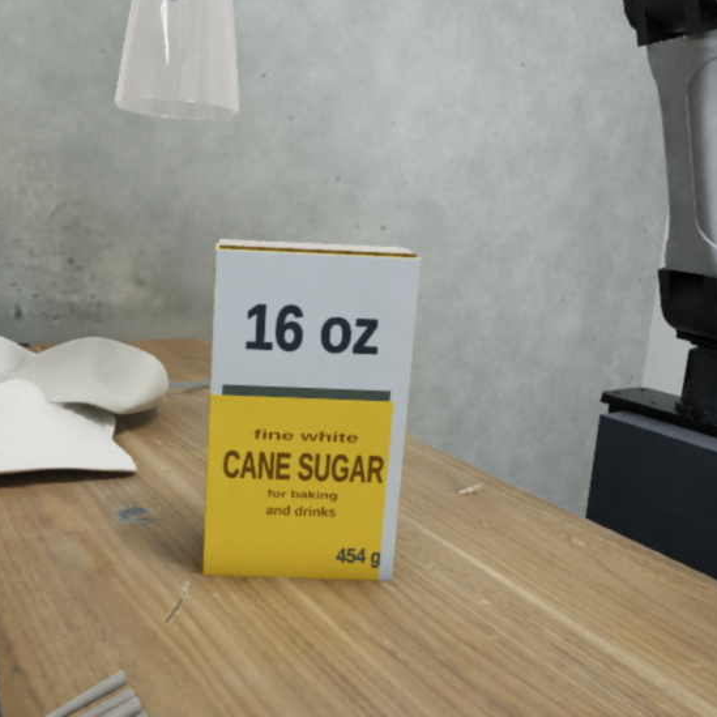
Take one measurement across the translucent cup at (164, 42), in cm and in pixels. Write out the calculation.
Real size ≈ 7.1 cm
Opposite edges: (125, 42), (235, 42)
Apparent size = 235 − 125 = 110 px
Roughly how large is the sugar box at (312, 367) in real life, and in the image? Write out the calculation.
Real size ≈ 16.8 cm
Opposite edges: (303, 578), (318, 244)
Apparent size = √((318 − 303)² + (578 − 244)²) = 334 px
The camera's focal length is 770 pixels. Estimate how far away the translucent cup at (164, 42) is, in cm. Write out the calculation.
Distance from the camera = focal length × real size ÷ apparent size = 770 × 7.1 ÷ 110 = 49.7 cm
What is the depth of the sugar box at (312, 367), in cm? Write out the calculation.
Distance from the camera = focal length × real size ÷ apparent size = 770 × 16.8 ÷ 334 = 38.7 cm
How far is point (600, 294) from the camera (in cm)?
133.5
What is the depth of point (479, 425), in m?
1.268
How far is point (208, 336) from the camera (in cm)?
102.0
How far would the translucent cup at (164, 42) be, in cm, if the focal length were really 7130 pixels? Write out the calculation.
Distance from the camera = focal length × real size ÷ apparent size = 7130 × 7.1 ÷ 110 = 460.2 cm
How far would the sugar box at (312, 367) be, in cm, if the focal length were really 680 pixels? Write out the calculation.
Distance from the camera = focal length × real size ÷ apparent size = 680 × 16.8 ÷ 334 = 34.2 cm
